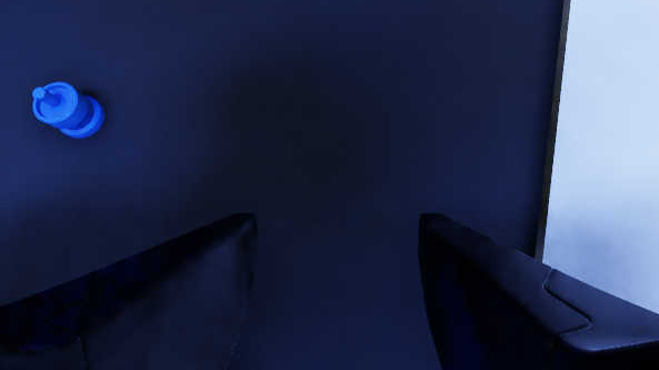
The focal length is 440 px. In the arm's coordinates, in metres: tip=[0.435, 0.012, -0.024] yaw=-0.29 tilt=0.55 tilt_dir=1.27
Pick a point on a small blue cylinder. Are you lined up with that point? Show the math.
Small blue cylinder: pixel (79, 122)
Going straight down, the gripper lands at: (343, 249)
Offset right in the image ≈ -0.084 m
Offset up in the image ≈ 0.040 m
Image right, in the arm's axes = (cos(yaw), sin(yaw)) = (cos(-0.29), sin(-0.29)) = (0.958, -0.286)
Image up, in the arm's axes = (-sin(yaw), cos(yaw)) = (0.286, 0.958)
Move = offset right × image right + offset up × image up = -0.084 × (0.958, -0.286) + 0.040 × (0.286, 0.958) = (-0.069, 0.062) m
New position = tip + move = (0.435, 0.012) + (-0.069, 0.062) = (0.366, 0.074) m
Length of the move = √((-0.069)² + 0.062²) = 0.093 m
Lined up (within 0.02 m)? 0.093 ≥ 0.02, so no
